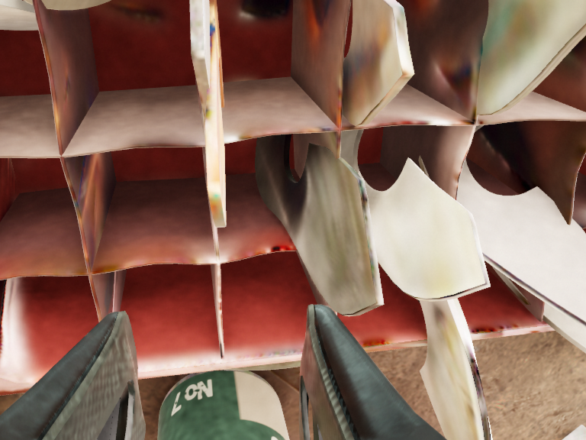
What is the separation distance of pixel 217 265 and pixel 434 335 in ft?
0.385

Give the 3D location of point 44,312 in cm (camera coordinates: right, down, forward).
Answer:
(-14.2, 5.3, 29.2)

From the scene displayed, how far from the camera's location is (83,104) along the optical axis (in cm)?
24.5

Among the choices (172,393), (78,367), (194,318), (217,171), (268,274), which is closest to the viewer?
(78,367)

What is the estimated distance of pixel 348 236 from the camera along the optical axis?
211mm

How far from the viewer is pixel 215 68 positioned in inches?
6.48

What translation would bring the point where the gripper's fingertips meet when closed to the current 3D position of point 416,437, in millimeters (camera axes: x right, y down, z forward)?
(28, 2, -37)

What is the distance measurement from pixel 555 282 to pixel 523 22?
118 millimetres

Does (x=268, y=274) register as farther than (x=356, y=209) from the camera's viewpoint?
Yes

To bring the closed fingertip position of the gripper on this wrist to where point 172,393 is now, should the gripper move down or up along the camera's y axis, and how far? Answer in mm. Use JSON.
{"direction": "down", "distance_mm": 183}

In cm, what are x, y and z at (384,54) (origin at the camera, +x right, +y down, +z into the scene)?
(2.7, -5.0, 16.0)

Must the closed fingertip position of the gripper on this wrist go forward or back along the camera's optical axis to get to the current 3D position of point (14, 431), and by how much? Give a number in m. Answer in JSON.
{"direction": "back", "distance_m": 0.037}

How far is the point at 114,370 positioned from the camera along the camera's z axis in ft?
0.261

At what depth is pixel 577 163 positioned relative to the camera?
25.6 cm

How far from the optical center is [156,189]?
308mm

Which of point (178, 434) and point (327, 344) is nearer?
point (327, 344)

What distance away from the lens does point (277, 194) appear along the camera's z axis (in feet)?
0.907

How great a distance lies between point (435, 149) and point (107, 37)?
0.605 ft

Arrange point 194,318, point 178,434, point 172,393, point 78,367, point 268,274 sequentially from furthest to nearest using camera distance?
point 172,393
point 178,434
point 268,274
point 194,318
point 78,367

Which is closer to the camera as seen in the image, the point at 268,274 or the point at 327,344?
the point at 327,344

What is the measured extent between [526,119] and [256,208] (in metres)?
0.138

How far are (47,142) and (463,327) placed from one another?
0.665 ft

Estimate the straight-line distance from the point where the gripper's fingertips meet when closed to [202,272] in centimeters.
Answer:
24.3

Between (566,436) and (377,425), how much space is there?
87.4 centimetres

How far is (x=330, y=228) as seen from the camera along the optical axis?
224 millimetres

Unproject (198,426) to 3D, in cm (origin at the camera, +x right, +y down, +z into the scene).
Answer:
(-9.8, 21.5, 54.1)

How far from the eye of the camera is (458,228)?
0.697 ft
